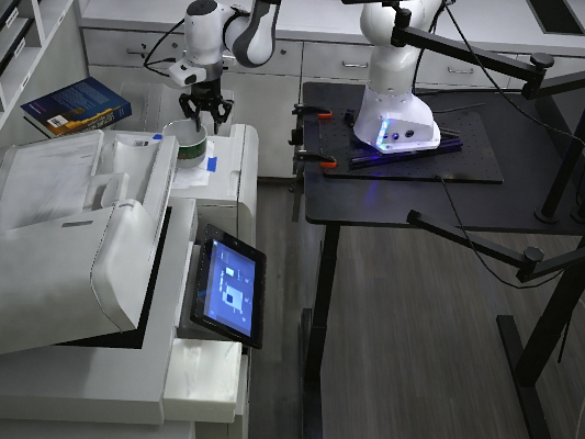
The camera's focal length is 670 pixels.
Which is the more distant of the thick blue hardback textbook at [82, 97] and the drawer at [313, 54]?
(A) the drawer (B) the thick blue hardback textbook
A
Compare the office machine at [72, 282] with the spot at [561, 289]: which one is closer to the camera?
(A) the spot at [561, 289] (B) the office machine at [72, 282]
B
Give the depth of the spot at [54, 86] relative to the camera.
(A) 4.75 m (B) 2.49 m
B
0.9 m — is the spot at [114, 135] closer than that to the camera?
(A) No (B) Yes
A
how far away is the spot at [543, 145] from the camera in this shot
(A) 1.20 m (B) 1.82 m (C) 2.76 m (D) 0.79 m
B
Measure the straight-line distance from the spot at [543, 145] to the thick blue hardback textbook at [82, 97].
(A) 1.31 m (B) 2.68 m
A
